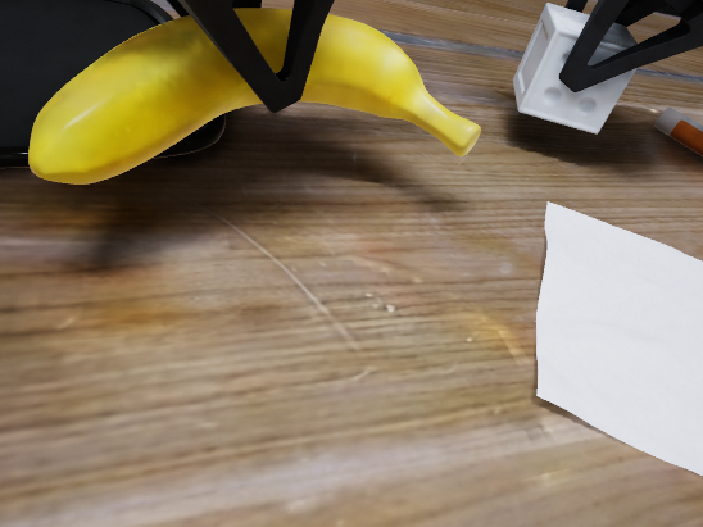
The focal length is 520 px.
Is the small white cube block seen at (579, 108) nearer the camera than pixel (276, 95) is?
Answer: No
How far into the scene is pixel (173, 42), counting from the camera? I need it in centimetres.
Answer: About 17.1 cm.
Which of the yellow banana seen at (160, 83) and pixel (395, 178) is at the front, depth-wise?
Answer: The closer one is the yellow banana seen at (160, 83).
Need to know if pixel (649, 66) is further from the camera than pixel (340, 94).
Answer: Yes
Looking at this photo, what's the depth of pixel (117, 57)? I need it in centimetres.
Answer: 16.3 cm or so.
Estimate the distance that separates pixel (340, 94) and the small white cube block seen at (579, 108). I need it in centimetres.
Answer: About 16.7 cm.
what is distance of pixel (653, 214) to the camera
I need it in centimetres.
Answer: I'd estimate 31.9 cm.
